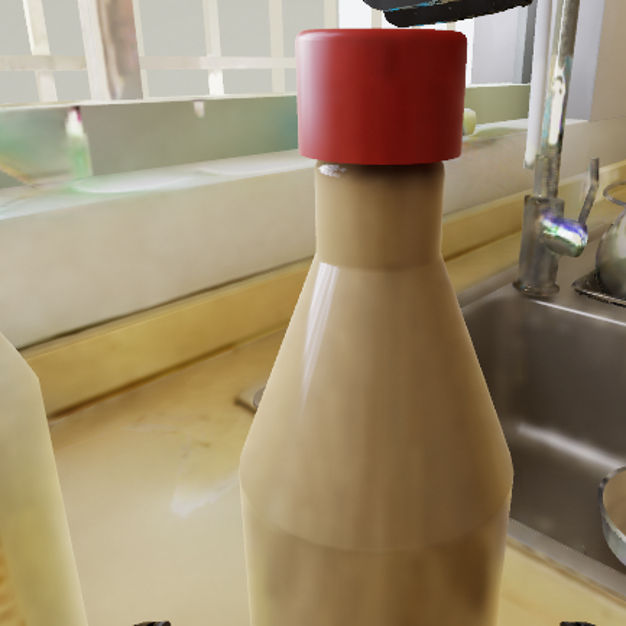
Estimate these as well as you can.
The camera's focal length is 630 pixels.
Operator: Relative to my gripper, is point (46,545) on the left or the right?
Robot: Left.
Operator: How much reach is still needed along the approach axis to get level with point (46,545)?
Robot: 1.1 in.
Operator: Point (44,483) - up or down from the gripper axis in the wrist image?
Robot: Up.
Operator: Exercise: find the lateral displacement from the fingertips to point (44,483).
Robot: Left 4.0 in.
Operator: How far to go forward till I'm level with point (44,483)?
Robot: 1.1 in.
